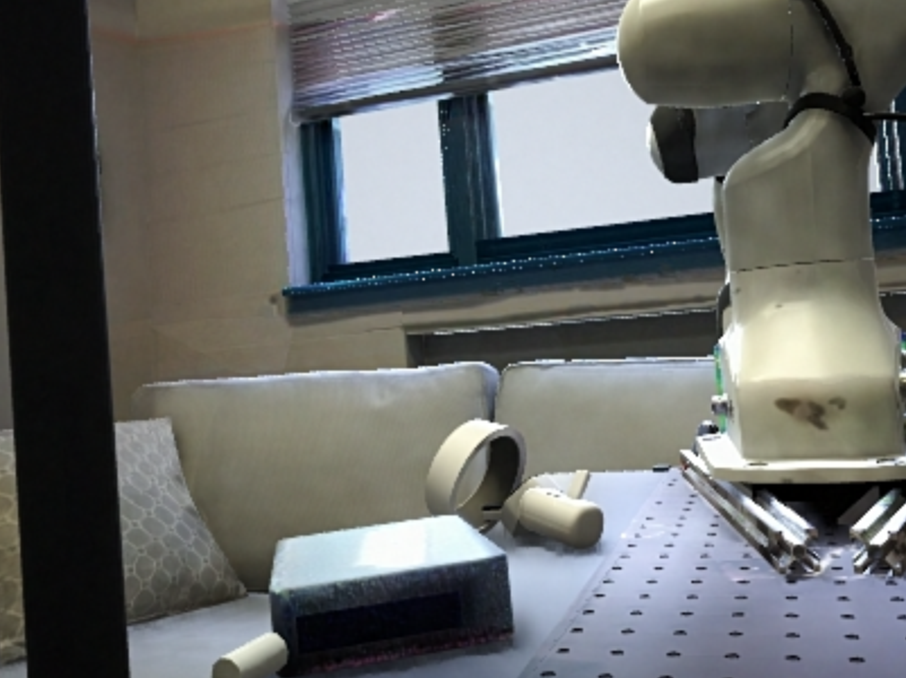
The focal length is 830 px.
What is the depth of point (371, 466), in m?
1.78
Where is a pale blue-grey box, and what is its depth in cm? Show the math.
Position in the image: (419, 581)
Endpoints: (271, 610), (508, 576)
Apparent size = √((508 − 271)² + (610 − 576)²) = 239 px
True size ≈ 11.6 cm
Distance = focal length × true size ÷ apparent size = 830 × 11.6 ÷ 239 = 40.3 cm
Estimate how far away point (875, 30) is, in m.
0.61
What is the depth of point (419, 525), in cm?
51.3
